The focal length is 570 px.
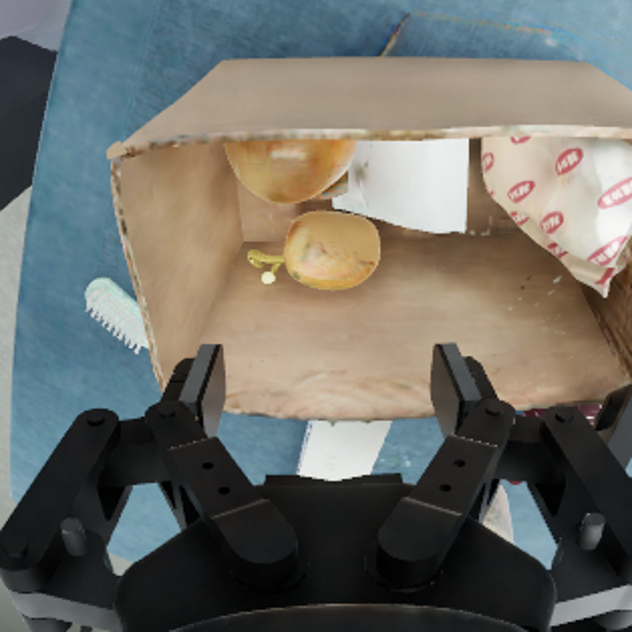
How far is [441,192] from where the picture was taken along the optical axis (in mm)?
301

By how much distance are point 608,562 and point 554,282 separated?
9.57 inches

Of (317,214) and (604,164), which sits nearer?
(604,164)

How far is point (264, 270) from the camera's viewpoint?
0.362m

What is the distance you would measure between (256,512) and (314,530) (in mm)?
14

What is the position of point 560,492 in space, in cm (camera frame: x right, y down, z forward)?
(6.5, 5.1, 14.3)

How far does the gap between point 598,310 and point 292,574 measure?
0.251 metres

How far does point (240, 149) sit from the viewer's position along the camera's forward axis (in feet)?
0.994

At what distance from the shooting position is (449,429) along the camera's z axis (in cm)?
16.7

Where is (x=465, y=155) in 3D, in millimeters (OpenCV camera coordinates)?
(84, -87, 303)

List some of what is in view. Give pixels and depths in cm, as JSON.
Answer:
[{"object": "light green brush", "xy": [105, 292], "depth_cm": 44.0}]

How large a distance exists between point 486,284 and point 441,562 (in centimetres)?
24.9

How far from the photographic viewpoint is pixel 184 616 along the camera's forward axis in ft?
0.304

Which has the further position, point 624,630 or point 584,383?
point 584,383

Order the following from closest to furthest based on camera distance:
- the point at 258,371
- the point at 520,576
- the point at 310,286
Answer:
the point at 520,576 → the point at 258,371 → the point at 310,286

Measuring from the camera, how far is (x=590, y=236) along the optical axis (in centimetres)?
23.8

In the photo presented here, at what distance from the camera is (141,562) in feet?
0.341

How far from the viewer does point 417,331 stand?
30.7cm
